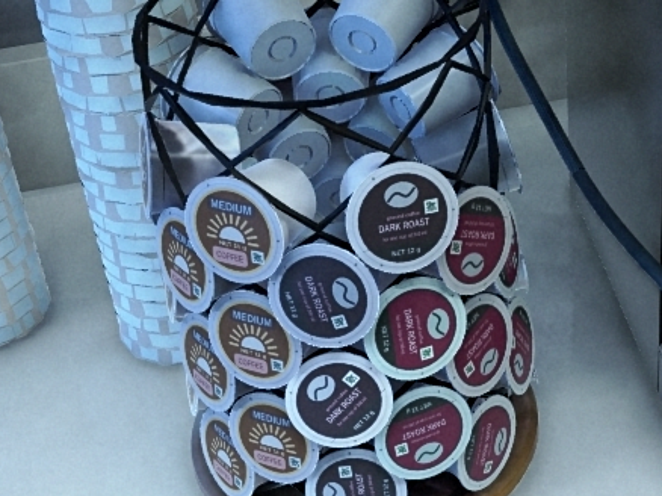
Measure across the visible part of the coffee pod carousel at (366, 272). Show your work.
True size ≈ 17.8 cm
Endpoints: (164, 288), (524, 260)
Size in the image = √((524 - 164)² + (288 - 260)²) = 361 px
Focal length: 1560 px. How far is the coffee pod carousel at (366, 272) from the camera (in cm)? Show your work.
Depth = focal length × true size / size in the image = 1560 × 17.8 / 361 = 76.9 cm
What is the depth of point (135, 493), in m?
0.869
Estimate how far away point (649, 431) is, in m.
0.863
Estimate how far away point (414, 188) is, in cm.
67.5
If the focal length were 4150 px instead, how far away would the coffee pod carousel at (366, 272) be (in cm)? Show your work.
Depth = focal length × true size / size in the image = 4150 × 17.8 / 361 = 204.6 cm
